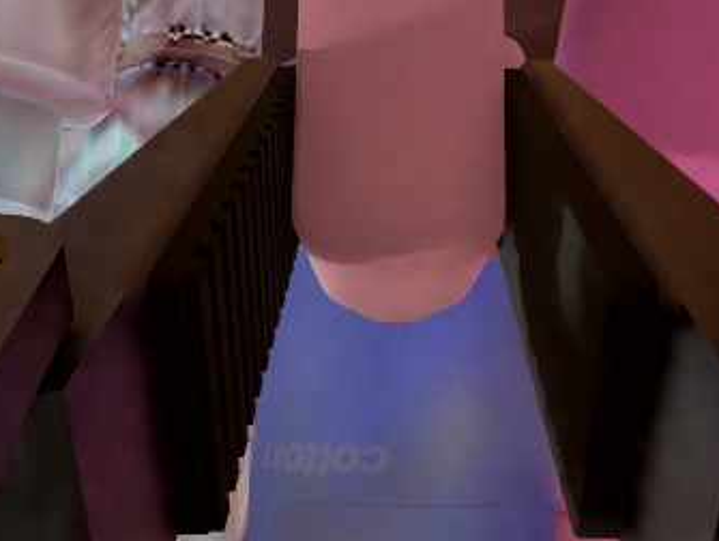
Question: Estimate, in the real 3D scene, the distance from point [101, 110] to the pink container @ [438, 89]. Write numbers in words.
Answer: forty-eight millimetres

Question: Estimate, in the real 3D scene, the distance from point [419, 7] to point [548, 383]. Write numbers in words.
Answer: forty-nine millimetres

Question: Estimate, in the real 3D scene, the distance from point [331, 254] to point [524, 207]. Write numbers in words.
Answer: twenty-four millimetres

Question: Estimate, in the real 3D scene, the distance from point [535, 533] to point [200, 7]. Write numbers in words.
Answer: one hundred twenty-nine millimetres

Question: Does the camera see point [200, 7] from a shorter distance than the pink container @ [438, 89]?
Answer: no

